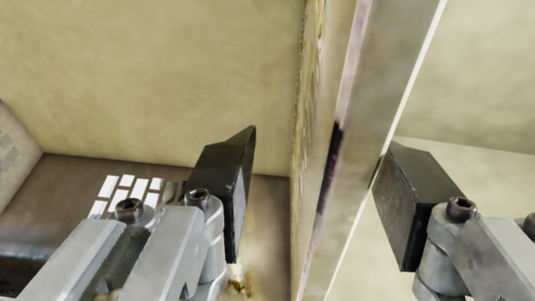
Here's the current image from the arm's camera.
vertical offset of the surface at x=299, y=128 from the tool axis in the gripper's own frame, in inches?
The up/down offset of the surface at x=299, y=128 from the tool axis, in the gripper's frame, is 1.5in down.
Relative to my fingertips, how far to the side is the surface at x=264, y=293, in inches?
The left-right offset of the surface at x=264, y=293 with respect to the end effector is 0.9in left.
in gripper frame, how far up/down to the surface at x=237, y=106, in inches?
The TCP, moving up or down in the tool frame to center on the surface at x=237, y=106, needs to go 1.5in down.
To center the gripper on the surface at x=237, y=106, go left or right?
The surface at x=237, y=106 lies to the gripper's left.
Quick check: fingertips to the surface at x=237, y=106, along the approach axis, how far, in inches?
For the fingertips to be even with the surface at x=237, y=106, the arm must advance 5.6in.
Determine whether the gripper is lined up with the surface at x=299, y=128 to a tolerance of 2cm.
no
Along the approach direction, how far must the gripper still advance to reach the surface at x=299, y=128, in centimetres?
Along where the gripper points, the separation between its tips and the surface at x=299, y=128 is 9.3cm.
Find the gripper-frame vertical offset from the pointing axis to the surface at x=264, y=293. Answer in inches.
The gripper's vertical error to the surface at x=264, y=293, expressed in its own frame, is 7.1in down.
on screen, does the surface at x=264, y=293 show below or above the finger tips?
The surface at x=264, y=293 appears below the finger tips in the shot.
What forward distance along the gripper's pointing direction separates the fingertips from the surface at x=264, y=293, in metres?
Depth-wise, along the approach, the surface at x=264, y=293 lies in front of the fingers by 0.078m.
